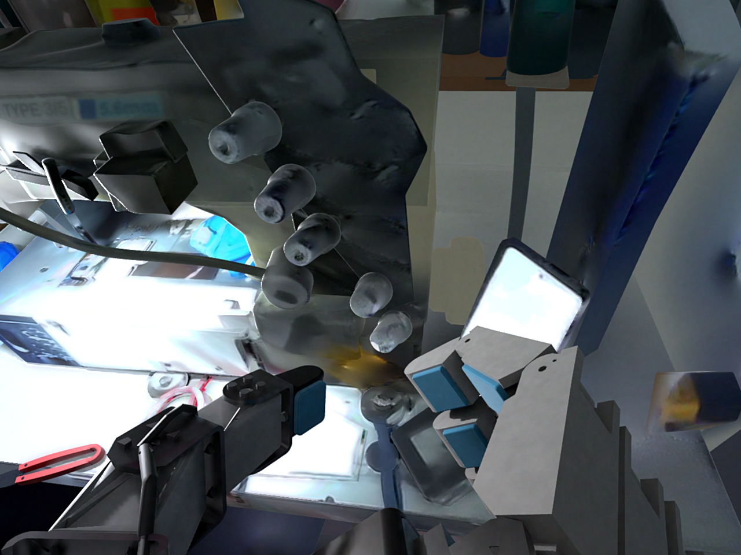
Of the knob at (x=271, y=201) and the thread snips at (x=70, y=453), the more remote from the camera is the thread snips.
